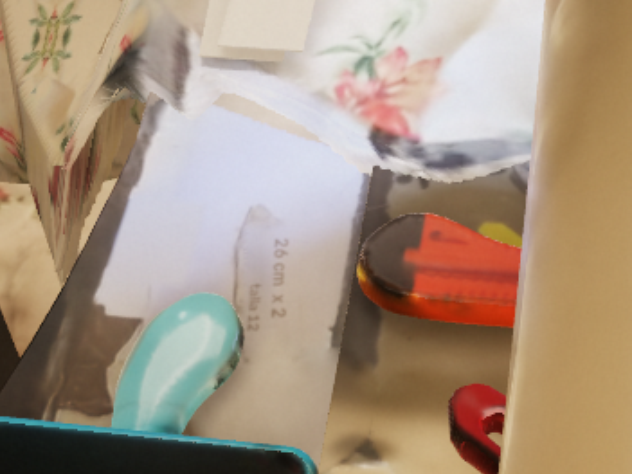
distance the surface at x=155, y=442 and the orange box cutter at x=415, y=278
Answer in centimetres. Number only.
11.2
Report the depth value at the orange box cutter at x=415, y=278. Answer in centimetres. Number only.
45.6
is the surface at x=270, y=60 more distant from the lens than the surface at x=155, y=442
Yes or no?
yes
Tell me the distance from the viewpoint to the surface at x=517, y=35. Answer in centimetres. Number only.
54.2
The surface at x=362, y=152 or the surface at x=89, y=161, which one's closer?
surface at x=362, y=152
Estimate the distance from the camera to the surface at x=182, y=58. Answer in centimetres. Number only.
54.6
